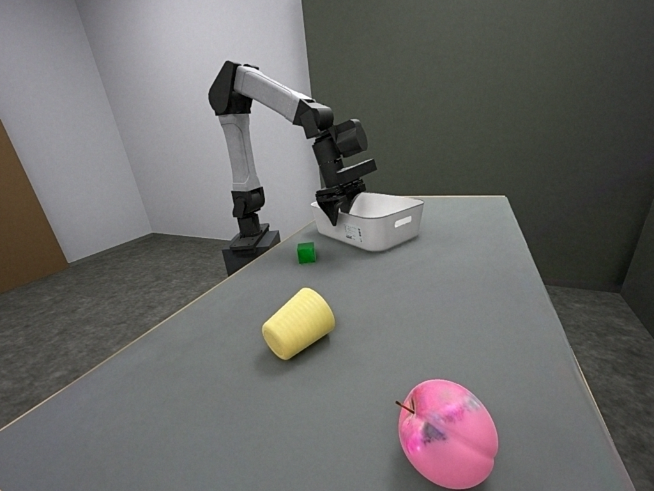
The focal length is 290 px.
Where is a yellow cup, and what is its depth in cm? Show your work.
Pixel: (283, 336)
Opposite edges: (267, 343), (326, 303)
Size in pixels = sqrt((326 - 267)^2 + (343 - 303)^2) = 71 px
Actual size ≈ 10.1 cm
Depth = focal length * actual size / size in pixels = 290 * 10.1 / 71 = 41.3 cm
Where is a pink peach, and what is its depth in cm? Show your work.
Pixel: (463, 445)
Opposite edges: (409, 460), (485, 409)
Size in pixels = sqrt((485 - 409)^2 + (460 - 409)^2) = 92 px
Actual size ≈ 7.5 cm
Depth = focal length * actual size / size in pixels = 290 * 7.5 / 92 = 23.6 cm
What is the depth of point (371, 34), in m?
1.772
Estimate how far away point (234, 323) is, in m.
0.499
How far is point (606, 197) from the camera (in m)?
1.583
